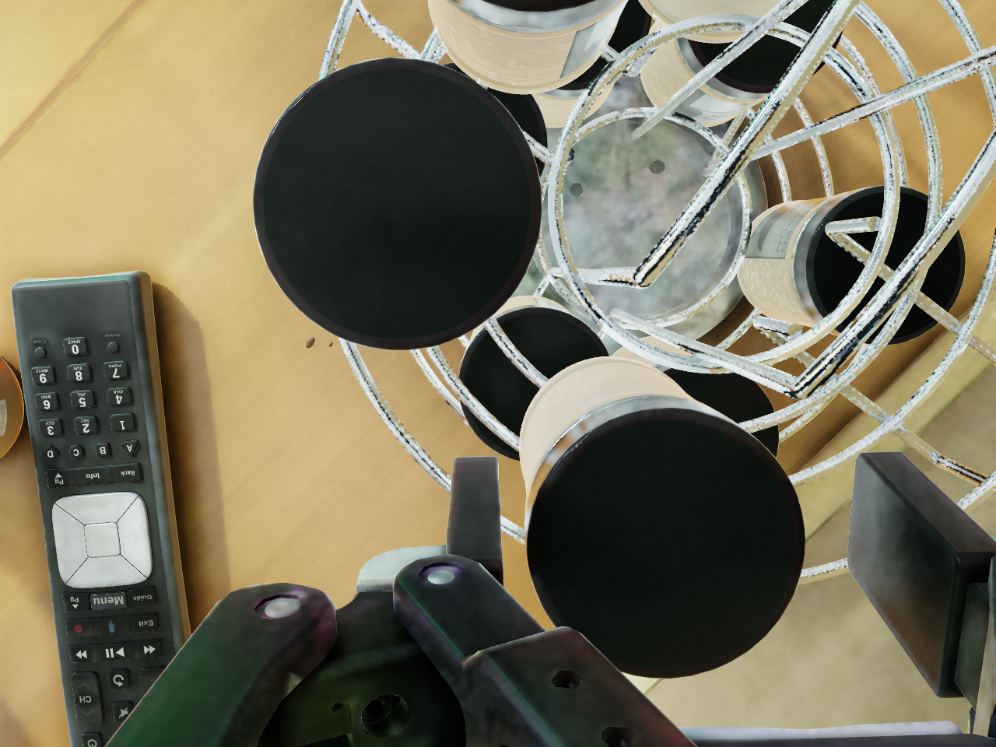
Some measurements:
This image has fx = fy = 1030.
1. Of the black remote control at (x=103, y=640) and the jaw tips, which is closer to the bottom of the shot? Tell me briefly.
The black remote control at (x=103, y=640) is nearer the bottom of the shot than the jaw tips.
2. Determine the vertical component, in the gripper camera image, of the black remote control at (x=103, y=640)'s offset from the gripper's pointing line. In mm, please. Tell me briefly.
Estimate: 138 millimeters down.
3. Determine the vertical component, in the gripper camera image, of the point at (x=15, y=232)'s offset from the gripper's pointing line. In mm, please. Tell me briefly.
Estimate: 6 millimeters up.
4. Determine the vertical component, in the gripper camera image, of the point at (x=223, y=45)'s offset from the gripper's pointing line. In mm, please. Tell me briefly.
Estimate: 73 millimeters up.
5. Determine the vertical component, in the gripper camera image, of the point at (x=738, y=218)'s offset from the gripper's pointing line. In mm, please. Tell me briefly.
Estimate: 12 millimeters up.
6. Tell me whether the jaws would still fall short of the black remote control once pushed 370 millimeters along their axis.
No.
